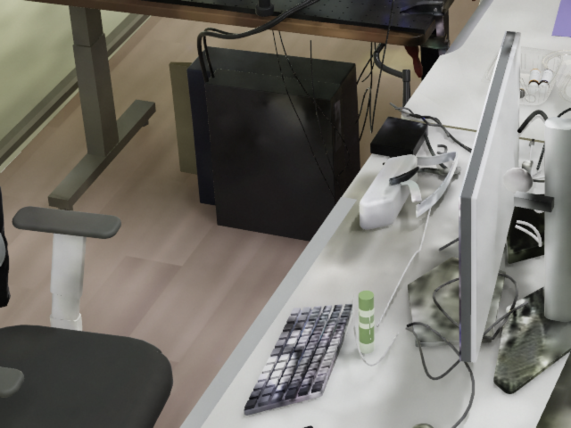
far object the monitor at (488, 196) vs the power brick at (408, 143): the power brick
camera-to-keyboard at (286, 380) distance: 11.0 ft
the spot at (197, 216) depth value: 17.0 ft
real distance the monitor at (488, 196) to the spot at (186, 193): 7.2 ft
